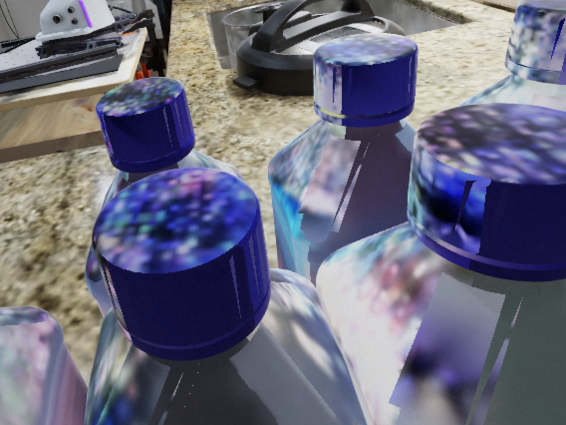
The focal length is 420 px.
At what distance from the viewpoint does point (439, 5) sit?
2.566 ft

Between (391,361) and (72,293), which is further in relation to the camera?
(72,293)

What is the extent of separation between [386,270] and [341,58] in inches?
2.39

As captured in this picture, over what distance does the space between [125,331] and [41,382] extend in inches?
1.87

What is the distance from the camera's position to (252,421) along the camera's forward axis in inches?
3.23

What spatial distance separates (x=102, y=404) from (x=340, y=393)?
0.156 ft

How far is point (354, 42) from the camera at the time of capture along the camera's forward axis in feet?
0.449

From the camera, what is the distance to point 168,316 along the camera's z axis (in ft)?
0.222

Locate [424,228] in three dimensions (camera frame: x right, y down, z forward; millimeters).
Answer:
(25, 2, 94)

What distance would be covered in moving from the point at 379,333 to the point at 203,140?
15.40 inches

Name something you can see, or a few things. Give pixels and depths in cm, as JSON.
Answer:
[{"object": "water bottle", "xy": [187, 405], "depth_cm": 8.0}]

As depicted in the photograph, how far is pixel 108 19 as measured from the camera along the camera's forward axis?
996mm

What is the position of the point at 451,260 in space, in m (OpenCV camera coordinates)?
(0.028, 0.007, 0.092)

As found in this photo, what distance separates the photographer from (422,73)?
55.6 centimetres

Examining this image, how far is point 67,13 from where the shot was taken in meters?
0.931

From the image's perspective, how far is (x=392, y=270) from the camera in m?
0.107
